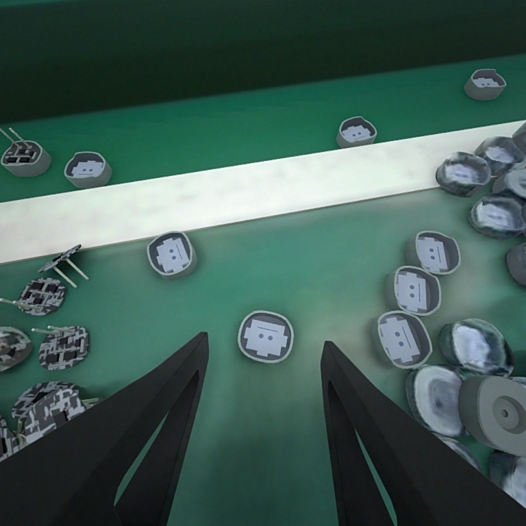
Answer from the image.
Aiming the tool tip at point (459, 79) without moving forward requires 17 centimetres right and 13 centimetres up.
Weighing point (363, 116) against the grey housing @ (421, 297), the one closer to the hand is the grey housing @ (421, 297).
The planar move that aligns the end effector with point (476, 51) is 20 centimetres right and 16 centimetres up.
The axial distance from the jaws to point (476, 51) is 26 centimetres.
